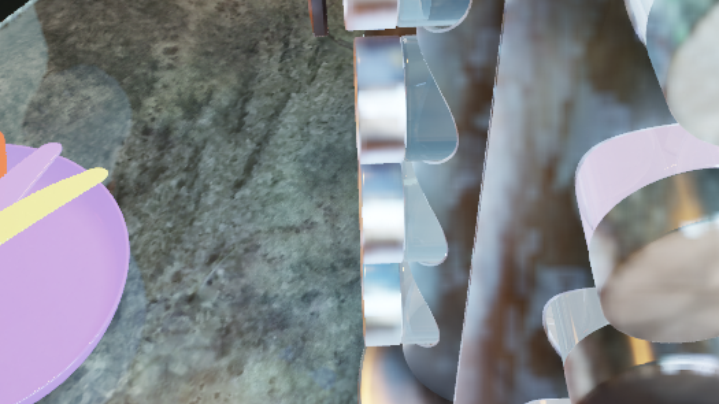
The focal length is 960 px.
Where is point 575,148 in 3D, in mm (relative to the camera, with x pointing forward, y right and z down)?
(222, 49, -12)

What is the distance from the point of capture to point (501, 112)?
9.71 inches

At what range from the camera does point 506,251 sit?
0.884ft

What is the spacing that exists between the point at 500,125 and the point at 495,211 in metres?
0.029

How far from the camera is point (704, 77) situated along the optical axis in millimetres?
169

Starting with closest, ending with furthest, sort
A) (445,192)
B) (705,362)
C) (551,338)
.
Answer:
(705,362), (551,338), (445,192)

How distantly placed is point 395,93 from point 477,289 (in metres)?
0.067

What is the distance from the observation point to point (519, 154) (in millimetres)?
242

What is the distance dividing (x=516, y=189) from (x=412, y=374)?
20.4cm

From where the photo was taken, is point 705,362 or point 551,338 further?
point 551,338

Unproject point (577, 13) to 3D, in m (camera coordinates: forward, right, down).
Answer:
(0.200, 0.045, -0.039)

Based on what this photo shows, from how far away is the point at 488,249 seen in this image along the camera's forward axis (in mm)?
282

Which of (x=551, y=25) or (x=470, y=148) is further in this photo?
(x=470, y=148)

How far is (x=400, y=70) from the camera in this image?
309mm

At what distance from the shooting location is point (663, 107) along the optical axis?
0.664 feet

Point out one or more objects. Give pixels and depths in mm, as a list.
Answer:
- yellow plastic knife (13,218): 491 mm

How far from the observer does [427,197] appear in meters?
0.345

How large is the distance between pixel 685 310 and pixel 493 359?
102mm
